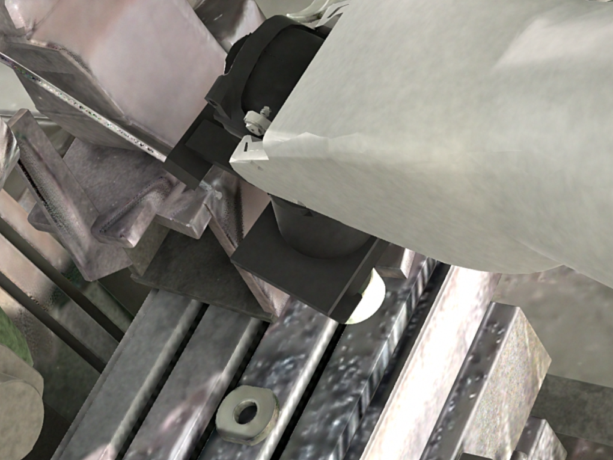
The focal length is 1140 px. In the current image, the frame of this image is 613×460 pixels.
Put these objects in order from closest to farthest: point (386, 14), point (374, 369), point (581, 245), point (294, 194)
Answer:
point (581, 245) < point (386, 14) < point (294, 194) < point (374, 369)

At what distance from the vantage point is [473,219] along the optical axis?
40.7 centimetres

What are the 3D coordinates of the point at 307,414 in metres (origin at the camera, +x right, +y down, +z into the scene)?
(0.001, 0.122, 0.755)

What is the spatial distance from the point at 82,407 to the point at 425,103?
0.541 metres

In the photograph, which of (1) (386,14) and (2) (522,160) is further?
(1) (386,14)

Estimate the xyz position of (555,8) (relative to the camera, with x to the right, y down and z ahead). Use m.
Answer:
(0.085, -0.076, 0.390)

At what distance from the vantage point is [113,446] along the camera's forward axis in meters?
0.824

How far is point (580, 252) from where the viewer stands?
358mm

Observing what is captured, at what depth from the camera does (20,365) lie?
0.363 m

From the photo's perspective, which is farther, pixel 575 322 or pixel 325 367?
pixel 575 322

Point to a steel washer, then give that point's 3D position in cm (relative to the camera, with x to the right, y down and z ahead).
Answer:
[248,432], at (-3.8, 13.4, 75.9)

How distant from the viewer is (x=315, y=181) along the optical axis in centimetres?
47.2

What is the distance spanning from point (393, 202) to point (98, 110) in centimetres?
34.4

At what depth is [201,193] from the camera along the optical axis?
2.450 feet

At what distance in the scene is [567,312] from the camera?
76.03 inches

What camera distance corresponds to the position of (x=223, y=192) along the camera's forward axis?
0.753 meters

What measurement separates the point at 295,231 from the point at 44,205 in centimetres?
19.8

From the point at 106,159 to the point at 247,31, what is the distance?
0.132 metres
